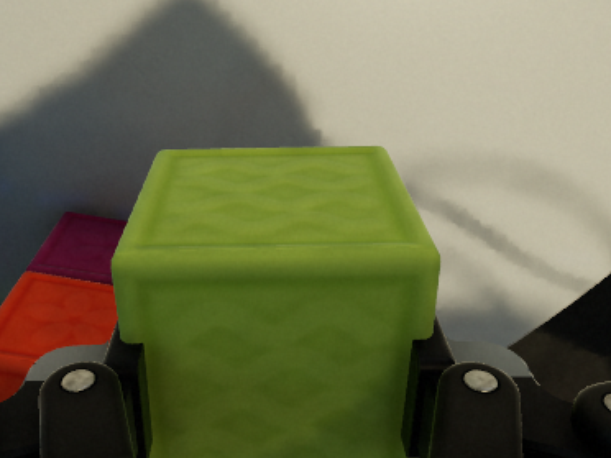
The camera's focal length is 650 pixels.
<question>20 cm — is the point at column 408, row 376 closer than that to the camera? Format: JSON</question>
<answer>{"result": true}</answer>
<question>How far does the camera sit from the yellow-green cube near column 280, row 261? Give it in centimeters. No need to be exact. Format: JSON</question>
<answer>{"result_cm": 10}</answer>
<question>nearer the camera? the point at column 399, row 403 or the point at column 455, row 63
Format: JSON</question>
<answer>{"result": "point at column 399, row 403"}</answer>
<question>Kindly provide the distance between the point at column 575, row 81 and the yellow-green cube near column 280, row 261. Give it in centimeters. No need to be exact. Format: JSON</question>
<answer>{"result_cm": 22}</answer>
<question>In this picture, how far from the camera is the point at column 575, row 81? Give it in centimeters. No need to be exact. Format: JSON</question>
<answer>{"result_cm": 28}</answer>
